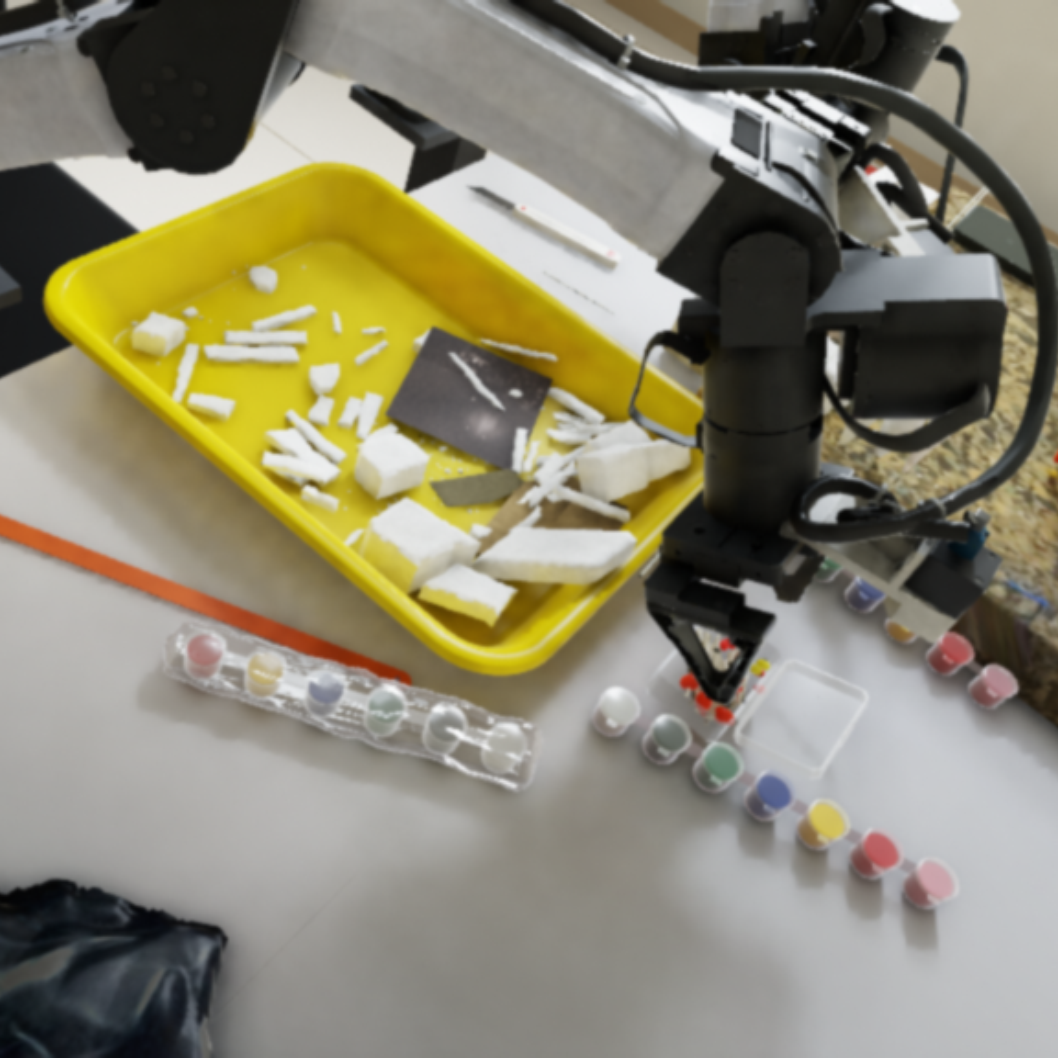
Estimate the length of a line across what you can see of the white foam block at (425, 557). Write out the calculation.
True size ≈ 9.2 cm
Edges: (369, 523), (504, 606)
Apparent size = √((504 − 369)² + (606 − 523)²) = 158 px
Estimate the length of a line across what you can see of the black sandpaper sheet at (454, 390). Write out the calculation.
True size ≈ 9.6 cm
Edges: (409, 369), (534, 427)
Apparent size = √((534 − 409)² + (427 − 369)²) = 138 px
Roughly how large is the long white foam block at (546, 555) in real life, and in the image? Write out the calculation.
True size ≈ 8.5 cm
Edges: (483, 553), (626, 559)
Apparent size = √((626 − 483)² + (559 − 553)²) = 143 px
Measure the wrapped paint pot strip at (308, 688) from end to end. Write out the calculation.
True size ≈ 20.3 cm
Edges: (165, 643), (537, 760)
Apparent size = √((537 − 165)² + (760 − 643)²) = 390 px
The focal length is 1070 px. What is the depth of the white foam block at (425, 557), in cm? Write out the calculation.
Distance from the camera = focal length × true size / apparent size = 1070 × 9.2 / 158 = 62.3 cm
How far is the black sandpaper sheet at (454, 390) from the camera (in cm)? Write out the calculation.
Distance from the camera = focal length × true size / apparent size = 1070 × 9.6 / 138 = 74.4 cm
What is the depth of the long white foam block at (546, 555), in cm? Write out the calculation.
Distance from the camera = focal length × true size / apparent size = 1070 × 8.5 / 143 = 63.6 cm
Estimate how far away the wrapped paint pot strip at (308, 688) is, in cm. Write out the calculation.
Distance from the camera = focal length × true size / apparent size = 1070 × 20.3 / 390 = 55.7 cm
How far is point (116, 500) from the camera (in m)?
0.64
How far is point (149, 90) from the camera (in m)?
0.44
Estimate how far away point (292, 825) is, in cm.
53.3
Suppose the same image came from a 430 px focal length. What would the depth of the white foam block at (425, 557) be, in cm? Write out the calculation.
Distance from the camera = focal length × true size / apparent size = 430 × 9.2 / 158 = 25.0 cm
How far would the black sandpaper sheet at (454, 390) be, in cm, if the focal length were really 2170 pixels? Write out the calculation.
Distance from the camera = focal length × true size / apparent size = 2170 × 9.6 / 138 = 151.0 cm
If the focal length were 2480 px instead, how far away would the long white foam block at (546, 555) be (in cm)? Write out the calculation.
Distance from the camera = focal length × true size / apparent size = 2480 × 8.5 / 143 = 147.4 cm
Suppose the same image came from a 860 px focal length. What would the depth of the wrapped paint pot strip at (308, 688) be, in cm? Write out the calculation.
Distance from the camera = focal length × true size / apparent size = 860 × 20.3 / 390 = 44.8 cm
